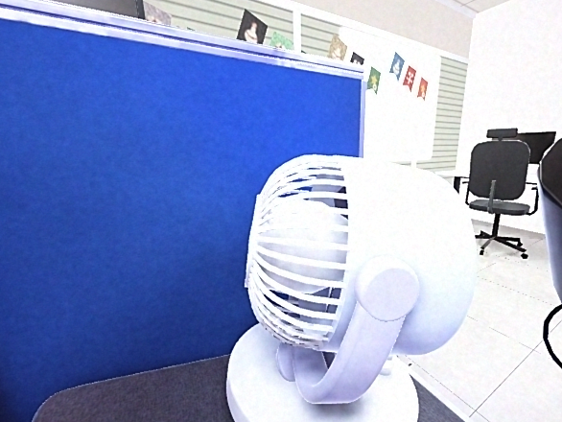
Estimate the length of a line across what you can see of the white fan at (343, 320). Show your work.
Physical size ≈ 16.8 cm
Edges: (251, 305), (451, 339)
Apparent size = √((451 − 251)² + (339 − 305)²) = 203 px
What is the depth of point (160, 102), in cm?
27.3
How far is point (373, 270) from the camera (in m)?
0.168
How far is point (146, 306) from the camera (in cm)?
30.4
